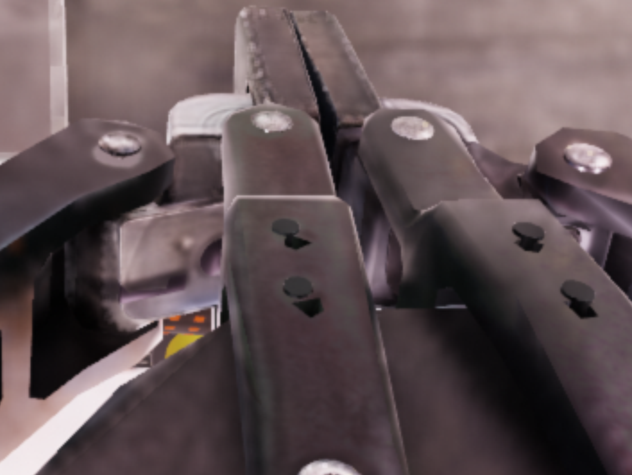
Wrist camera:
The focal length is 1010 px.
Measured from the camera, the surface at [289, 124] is 11.8 cm away.
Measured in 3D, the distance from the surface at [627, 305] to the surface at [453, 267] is 1.5 cm.
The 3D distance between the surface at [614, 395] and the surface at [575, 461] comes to 0.6 cm.
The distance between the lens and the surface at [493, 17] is 19.0 cm.
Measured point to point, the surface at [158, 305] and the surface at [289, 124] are 2.6 cm apart.
